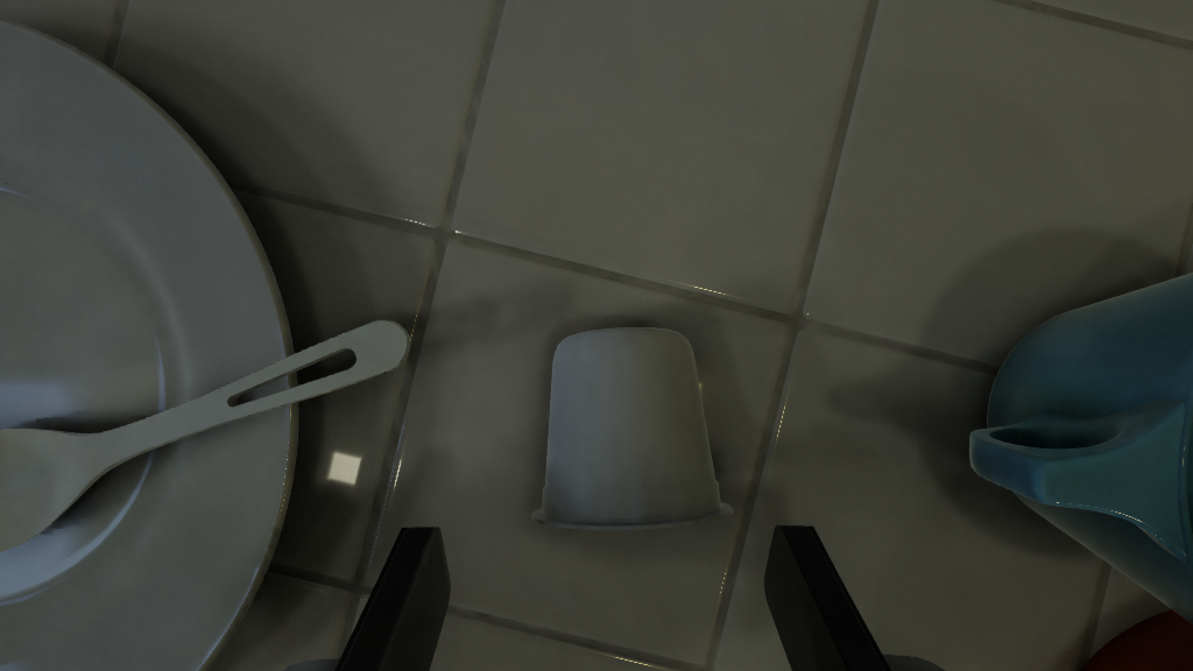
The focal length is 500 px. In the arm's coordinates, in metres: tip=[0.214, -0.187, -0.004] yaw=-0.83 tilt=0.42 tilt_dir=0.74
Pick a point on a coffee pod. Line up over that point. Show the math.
Coffee pod: pixel (640, 378)
Going straight down, the gripper lands at: (608, 519)
Gap right in the image ≈ 0.007 m
Gap up in the image ≈ 0.036 m
Image right, in the arm's axes = (cos(yaw), sin(yaw)) = (cos(-0.83), sin(-0.83)) = (0.675, -0.738)
Image up, in the arm's axes = (-sin(yaw), cos(yaw)) = (0.738, 0.675)
Move = gap right × image right + gap up × image up = 0.007 × (0.675, -0.738) + 0.036 × (0.738, 0.675) = (0.031, 0.019) m
Goal = tip + move = (0.214, -0.187) + (0.031, 0.019) = (0.245, -0.168) m
Length of the move = √(0.031² + 0.019²) = 0.036 m
Lined up before the move (within 0.02 m)? 0.036 ≥ 0.02, so no
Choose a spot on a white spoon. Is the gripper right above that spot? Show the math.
White spoon: pixel (63, 464)
Going straight down, the gripper lands at: (608, 519)
Gap right in the image ≈ -0.151 m
Gap up in the image ≈ 0.010 m
Image right, in the arm's axes = (cos(yaw), sin(yaw)) = (cos(-0.83), sin(-0.83)) = (0.675, -0.738)
Image up, in the arm's axes = (-sin(yaw), cos(yaw)) = (0.738, 0.675)
Move = gap right × image right + gap up × image up = -0.151 × (0.675, -0.738) + 0.010 × (0.738, 0.675) = (-0.095, 0.118) m
Goal = tip + move = (0.214, -0.187) + (-0.095, 0.118) = (0.119, -0.069) m
Length of the move = √((-0.095)² + 0.118²) = 0.151 m
Lined up (within 0.02 m)? 0.151 ≥ 0.02, so no
